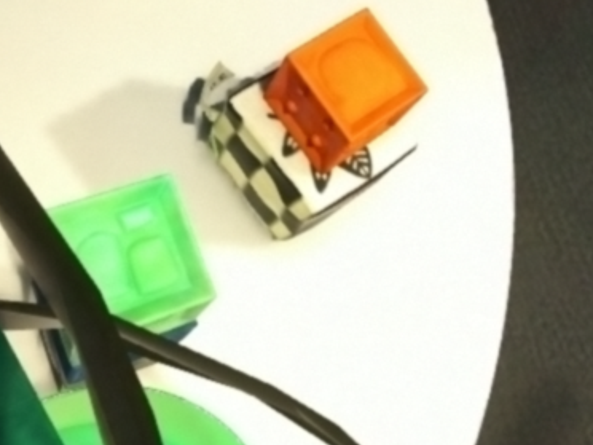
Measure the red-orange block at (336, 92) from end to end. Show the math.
Actual size ≈ 7.3 cm
Endpoints: (287, 129), (397, 47)
Size in the image = √((397 − 287)² + (129 − 47)²) = 137 px
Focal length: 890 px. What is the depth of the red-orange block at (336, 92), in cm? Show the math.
Distance from the camera = focal length × actual size / size in the image = 890 × 7.3 / 137 = 47.4 cm
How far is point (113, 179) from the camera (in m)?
0.503
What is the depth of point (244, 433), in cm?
48.5
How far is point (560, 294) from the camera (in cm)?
145.5
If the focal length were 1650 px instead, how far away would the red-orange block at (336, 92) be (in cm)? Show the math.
Distance from the camera = focal length × actual size / size in the image = 1650 × 7.3 / 137 = 87.9 cm
